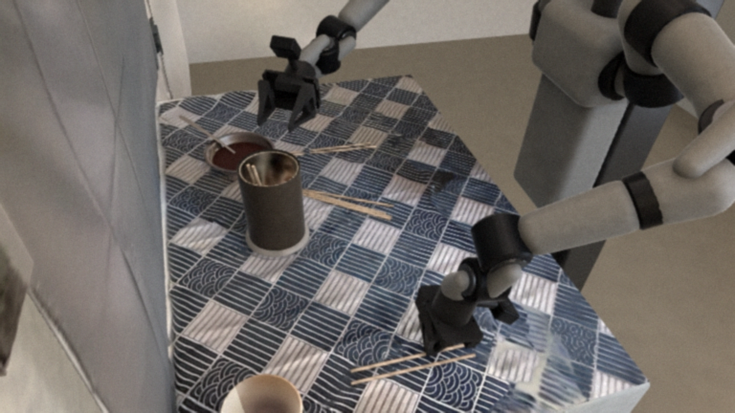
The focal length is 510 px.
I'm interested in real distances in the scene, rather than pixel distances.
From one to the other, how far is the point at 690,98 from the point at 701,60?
45 millimetres

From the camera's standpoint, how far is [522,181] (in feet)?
3.730

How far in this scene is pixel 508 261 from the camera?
58.9 cm

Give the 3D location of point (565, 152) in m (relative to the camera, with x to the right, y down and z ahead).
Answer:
(0.377, -0.103, 0.971)

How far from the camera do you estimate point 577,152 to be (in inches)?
37.64

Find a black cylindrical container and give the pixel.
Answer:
(283,196)

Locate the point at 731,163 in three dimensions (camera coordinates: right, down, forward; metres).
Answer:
(0.377, -0.044, 0.527)

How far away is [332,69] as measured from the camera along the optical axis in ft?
3.189

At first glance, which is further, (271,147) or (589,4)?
(271,147)

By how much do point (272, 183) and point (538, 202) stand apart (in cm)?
55.9

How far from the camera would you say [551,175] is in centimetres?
102.3

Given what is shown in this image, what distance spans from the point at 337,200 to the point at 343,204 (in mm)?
17

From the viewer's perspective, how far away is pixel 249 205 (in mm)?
876

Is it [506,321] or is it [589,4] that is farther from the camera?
[589,4]

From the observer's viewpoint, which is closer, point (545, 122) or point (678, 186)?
point (678, 186)

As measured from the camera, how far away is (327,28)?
97.9 cm

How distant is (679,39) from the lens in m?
0.631

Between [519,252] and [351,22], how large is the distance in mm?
613
